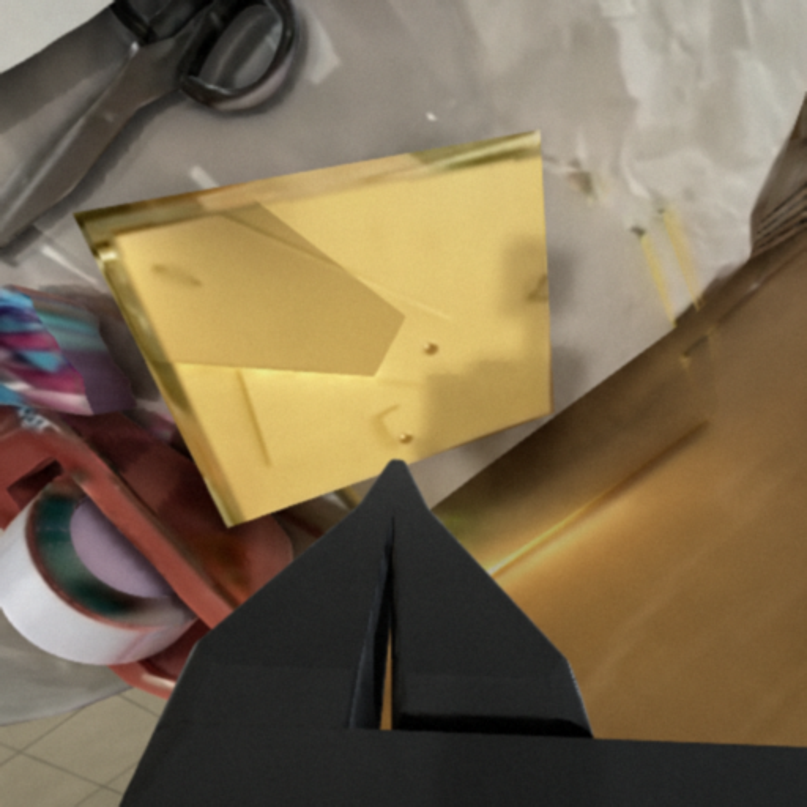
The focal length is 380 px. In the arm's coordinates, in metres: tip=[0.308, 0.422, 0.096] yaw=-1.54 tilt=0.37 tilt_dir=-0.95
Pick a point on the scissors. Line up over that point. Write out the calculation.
Scissors: at (183, 54)
Where the gripper would land: (340, 376)
Gap right in the image: about -0.069 m
Gap up in the image: about 0.162 m
Image right, in the arm's axes = (cos(yaw), sin(yaw)) = (cos(-1.54), sin(-1.54)) = (0.031, -1.000)
Image up, in the arm's axes = (-sin(yaw), cos(yaw)) = (1.000, 0.031)
Move = gap right * image right + gap up * image up = -0.069 * (0.031, -1.000) + 0.162 * (1.000, 0.031) = (0.160, 0.074) m
Goal = tip + move = (0.308, 0.422) + (0.160, 0.074) = (0.468, 0.496) m
Distance to move = sqrt(0.160^2 + 0.074^2) = 0.176 m
Already lined up (within 0.02 m)? 0.176 >= 0.02, so no
